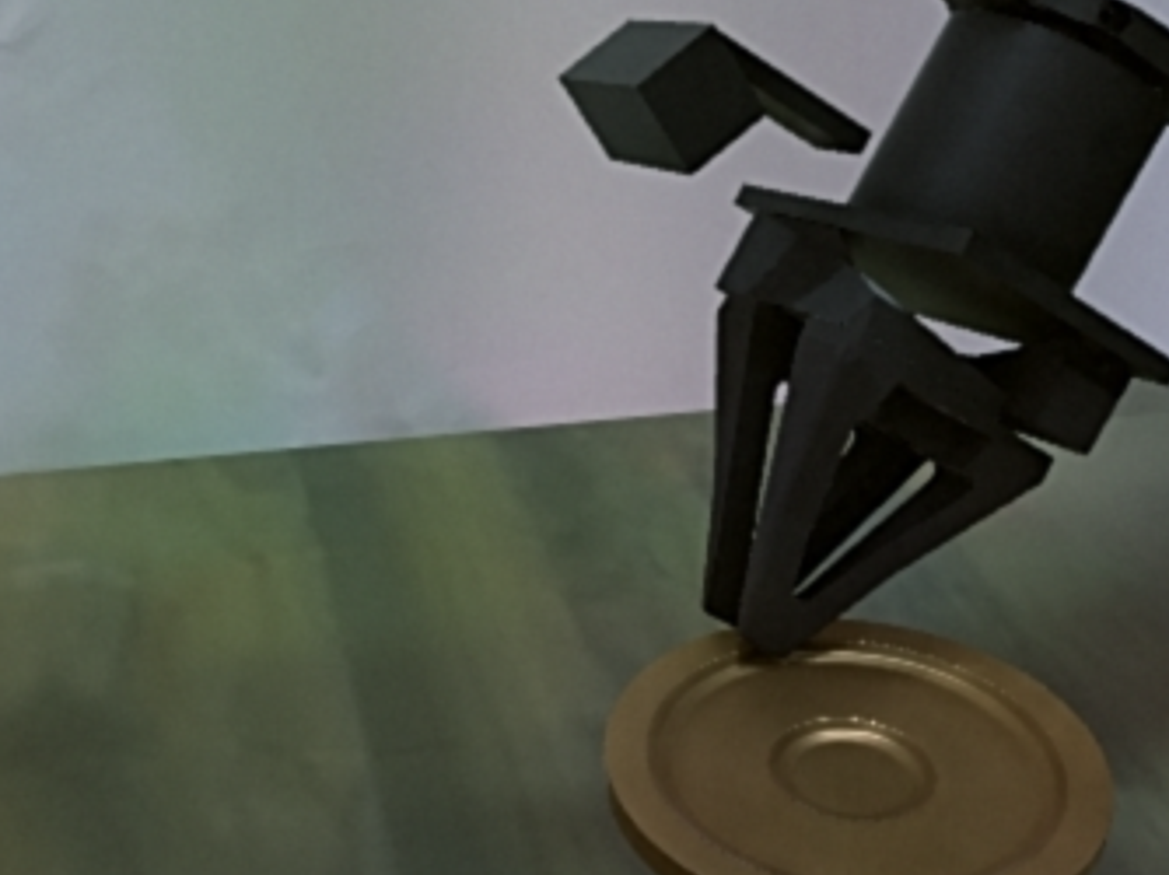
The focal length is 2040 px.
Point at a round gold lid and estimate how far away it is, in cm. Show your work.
Position in the image: (722, 761)
Edges: (606, 789), (1112, 789)
Apparent size = 1112 - 606 = 506 px
Physical size: about 11.0 cm
Distance = focal length * physical size / apparent size = 2040 * 11.0 / 506 = 44.3 cm
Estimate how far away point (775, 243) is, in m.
0.504
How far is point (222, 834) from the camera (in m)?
0.577
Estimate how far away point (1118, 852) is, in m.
0.550
